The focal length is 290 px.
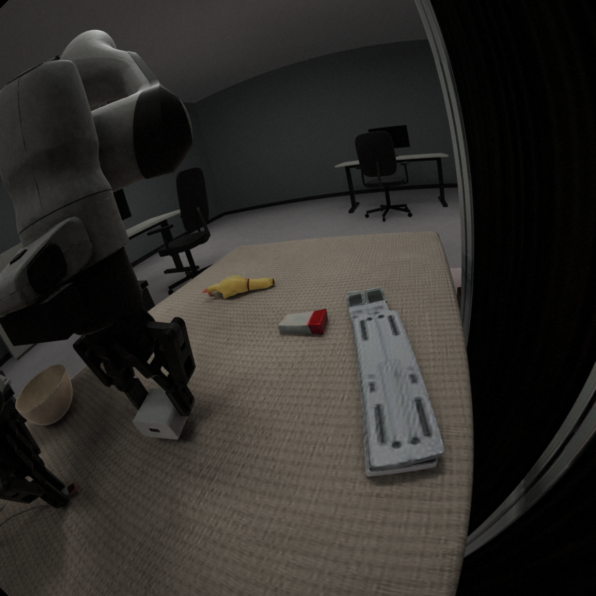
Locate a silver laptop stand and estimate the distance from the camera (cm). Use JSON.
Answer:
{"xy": [403, 432], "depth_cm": 20.3}

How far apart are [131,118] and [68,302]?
17.9 cm

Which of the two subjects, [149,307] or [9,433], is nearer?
[9,433]

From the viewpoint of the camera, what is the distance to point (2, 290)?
0.103 metres

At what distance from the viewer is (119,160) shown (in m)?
0.209

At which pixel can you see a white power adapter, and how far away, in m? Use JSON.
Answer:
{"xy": [167, 426], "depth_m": 0.231}

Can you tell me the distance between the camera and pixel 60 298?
0.409 feet

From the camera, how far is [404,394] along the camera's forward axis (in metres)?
0.238

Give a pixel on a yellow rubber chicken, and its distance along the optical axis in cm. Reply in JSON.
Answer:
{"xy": [242, 283], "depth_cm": 54.6}

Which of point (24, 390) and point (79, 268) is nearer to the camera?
point (79, 268)

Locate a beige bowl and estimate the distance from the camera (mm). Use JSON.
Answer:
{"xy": [51, 398], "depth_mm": 280}

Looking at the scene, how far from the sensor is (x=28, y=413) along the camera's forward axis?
251mm

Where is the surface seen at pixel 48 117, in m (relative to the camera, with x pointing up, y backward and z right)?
(0.120, -0.110, -0.166)

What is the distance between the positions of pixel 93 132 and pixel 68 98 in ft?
0.120

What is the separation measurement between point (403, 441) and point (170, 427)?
207 mm

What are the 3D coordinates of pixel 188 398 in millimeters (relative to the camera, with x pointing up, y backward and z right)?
(-98, -253, -106)

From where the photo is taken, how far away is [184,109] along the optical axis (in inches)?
8.88

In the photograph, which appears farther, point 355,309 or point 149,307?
point 149,307

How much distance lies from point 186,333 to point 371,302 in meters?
0.260

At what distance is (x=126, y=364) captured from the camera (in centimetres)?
22.6

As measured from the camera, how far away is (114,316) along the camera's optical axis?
0.185 m
